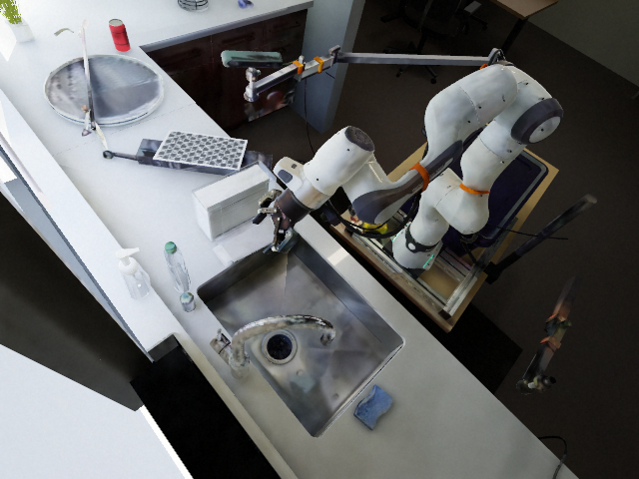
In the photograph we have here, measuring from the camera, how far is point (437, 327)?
2.153 meters

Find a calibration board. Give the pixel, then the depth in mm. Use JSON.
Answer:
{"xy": [175, 152], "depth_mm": 1287}

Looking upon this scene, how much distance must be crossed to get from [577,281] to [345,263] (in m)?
0.696

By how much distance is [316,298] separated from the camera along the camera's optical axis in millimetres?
1354

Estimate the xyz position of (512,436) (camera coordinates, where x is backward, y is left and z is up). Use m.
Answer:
(-1.054, -0.570, -0.581)

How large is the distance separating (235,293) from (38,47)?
142.1 centimetres

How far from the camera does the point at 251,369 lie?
1.021 m

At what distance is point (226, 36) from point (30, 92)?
3.383 feet

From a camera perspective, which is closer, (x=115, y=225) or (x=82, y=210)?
(x=82, y=210)

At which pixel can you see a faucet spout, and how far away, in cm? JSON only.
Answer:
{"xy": [283, 319], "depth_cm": 72.1}

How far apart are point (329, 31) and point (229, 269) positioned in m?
1.849

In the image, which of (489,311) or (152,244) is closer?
(152,244)

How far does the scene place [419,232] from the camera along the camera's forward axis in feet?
3.872

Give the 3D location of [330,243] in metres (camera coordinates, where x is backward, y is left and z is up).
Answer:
(-1.300, -0.042, -0.016)

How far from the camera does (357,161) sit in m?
0.695

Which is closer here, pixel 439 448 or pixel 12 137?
pixel 439 448

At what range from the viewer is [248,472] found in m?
0.892

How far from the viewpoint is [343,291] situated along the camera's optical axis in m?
1.307

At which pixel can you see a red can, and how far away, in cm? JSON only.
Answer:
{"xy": [118, 30], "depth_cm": 156.8}

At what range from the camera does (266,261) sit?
4.550 ft
